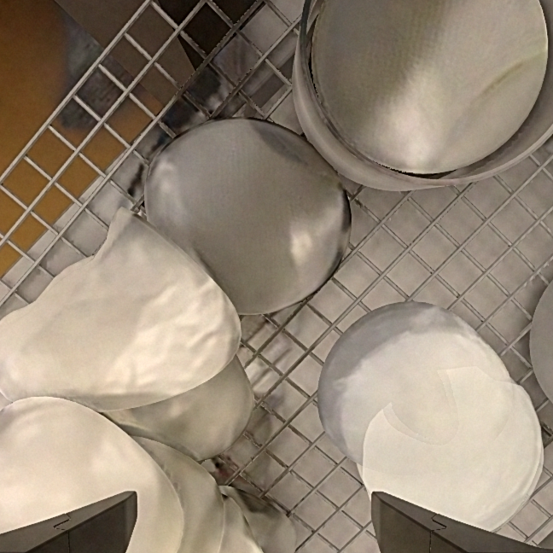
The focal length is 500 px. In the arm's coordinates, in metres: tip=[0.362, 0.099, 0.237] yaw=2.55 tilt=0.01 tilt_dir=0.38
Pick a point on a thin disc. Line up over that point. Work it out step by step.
Thin disc: pixel (454, 474)
Spot straight below the gripper: (261, 350)
Offset right in the image ≈ 0.135 m
Offset up in the image ≈ -0.078 m
Image right, in the arm's axes = (cos(yaw), sin(yaw)) = (cos(2.55), sin(2.55)) = (-0.830, 0.558)
Image up, in the arm's axes = (-sin(yaw), cos(yaw)) = (-0.558, -0.830)
Move = offset right * image right + offset up * image up = 0.135 * (-0.830, 0.558) + (-0.078) * (-0.558, -0.830) = (-0.069, 0.140) m
New position = tip + move = (0.362, 0.099) + (-0.069, 0.140) = (0.293, 0.239) m
Distance to move = sqrt((-0.069)^2 + 0.140^2) = 0.156 m
Already lined up (within 0.02 m)? 0.156 >= 0.02, so no
